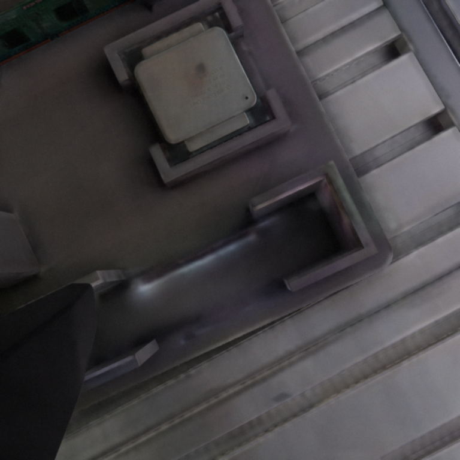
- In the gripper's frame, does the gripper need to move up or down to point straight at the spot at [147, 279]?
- In the gripper frame, the vertical direction toward the spot at [147, 279] is down.
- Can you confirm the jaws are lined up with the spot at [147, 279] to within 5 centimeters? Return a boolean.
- false
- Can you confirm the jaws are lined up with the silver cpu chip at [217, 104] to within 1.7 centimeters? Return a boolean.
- false
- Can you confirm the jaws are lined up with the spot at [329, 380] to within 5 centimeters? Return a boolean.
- false
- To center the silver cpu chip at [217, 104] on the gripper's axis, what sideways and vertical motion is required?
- Move the gripper 1.7 centimeters left and 2.3 centimeters up.
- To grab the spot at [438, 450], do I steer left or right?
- Right, judging by the image.
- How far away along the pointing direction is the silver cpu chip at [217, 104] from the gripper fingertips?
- Around 13.0 centimeters forward.
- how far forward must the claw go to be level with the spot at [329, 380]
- Looks like 11.0 centimeters.
